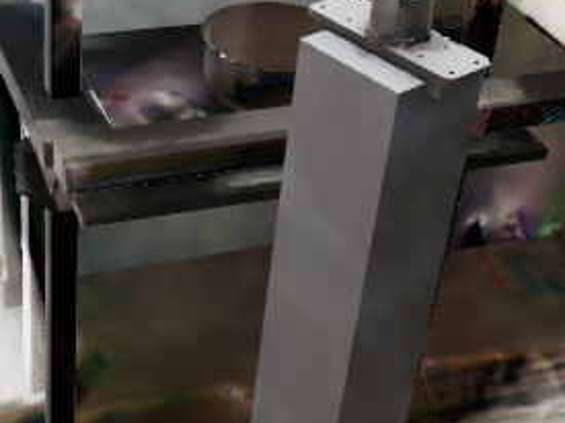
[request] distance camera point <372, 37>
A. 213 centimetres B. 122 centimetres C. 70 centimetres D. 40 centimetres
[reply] B.
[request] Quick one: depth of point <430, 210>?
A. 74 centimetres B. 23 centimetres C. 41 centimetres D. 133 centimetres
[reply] D.
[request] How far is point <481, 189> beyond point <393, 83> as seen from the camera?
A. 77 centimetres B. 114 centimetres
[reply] B.
